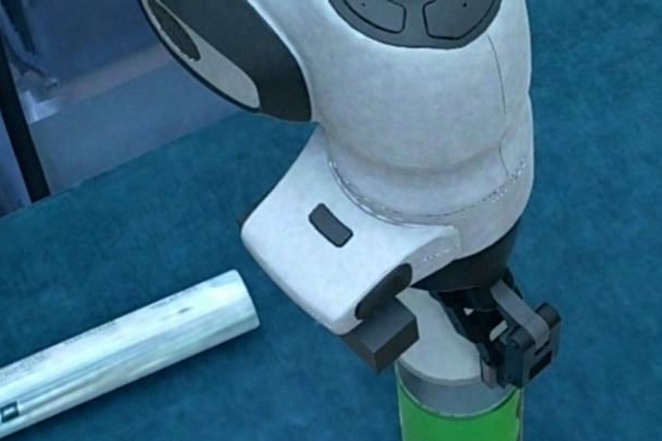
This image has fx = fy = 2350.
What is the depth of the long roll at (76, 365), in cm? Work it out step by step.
Actual size ≈ 3.7 cm
Endpoints: (66, 341), (90, 399)
Apparent size = sqrt((90 - 66)^2 + (399 - 341)^2) = 63 px
Depth = focal length * actual size / apparent size = 2350 * 3.7 / 63 = 138.0 cm
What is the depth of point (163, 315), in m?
1.402
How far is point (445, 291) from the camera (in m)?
1.067
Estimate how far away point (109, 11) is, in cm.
162.9
